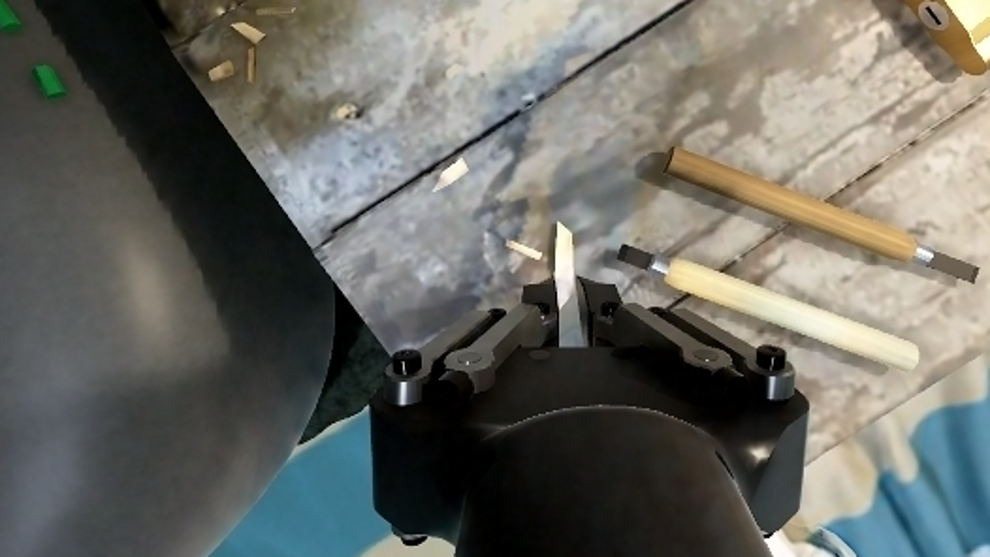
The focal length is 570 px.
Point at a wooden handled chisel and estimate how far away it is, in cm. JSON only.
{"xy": [829, 221], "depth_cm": 22.8}
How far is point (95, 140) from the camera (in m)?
0.271
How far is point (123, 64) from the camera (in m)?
0.302
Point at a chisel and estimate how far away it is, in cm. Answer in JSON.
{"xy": [708, 288], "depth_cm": 22.8}
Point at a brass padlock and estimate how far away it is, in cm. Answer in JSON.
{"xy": [974, 6], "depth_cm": 22.4}
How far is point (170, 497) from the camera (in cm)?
27.8
